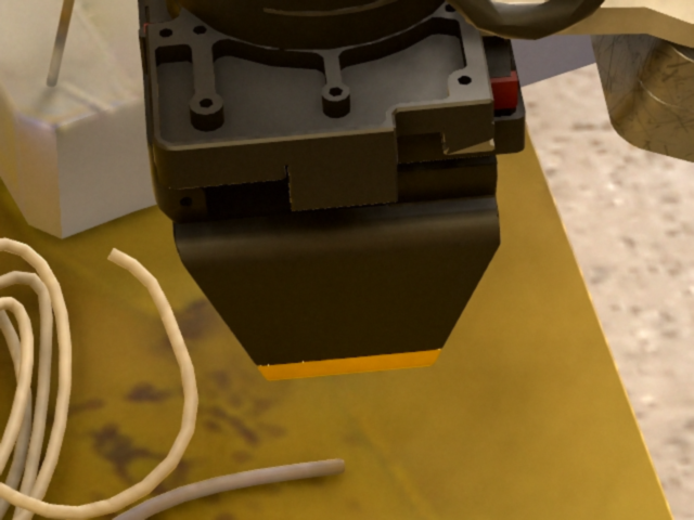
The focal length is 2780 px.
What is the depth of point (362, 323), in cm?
52.9
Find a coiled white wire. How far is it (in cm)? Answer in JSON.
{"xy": [16, 428], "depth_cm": 61.6}
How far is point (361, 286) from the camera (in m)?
0.521
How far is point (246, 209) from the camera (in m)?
0.514
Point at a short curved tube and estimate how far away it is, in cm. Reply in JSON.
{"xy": [322, 468], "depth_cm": 62.2}
